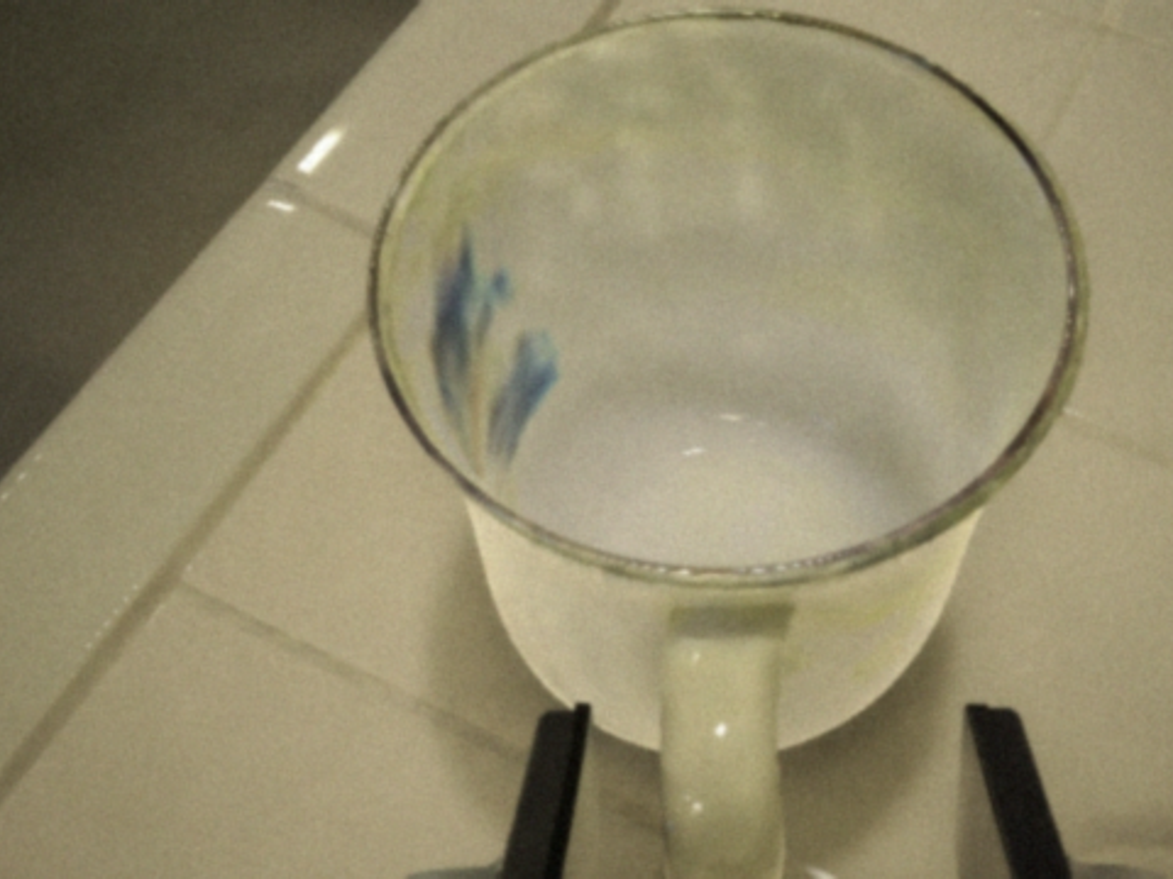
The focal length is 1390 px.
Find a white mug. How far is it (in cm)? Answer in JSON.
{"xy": [636, 438], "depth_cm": 27.2}
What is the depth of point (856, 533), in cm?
26.3
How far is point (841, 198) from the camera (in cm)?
22.1
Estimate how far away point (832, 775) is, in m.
0.248
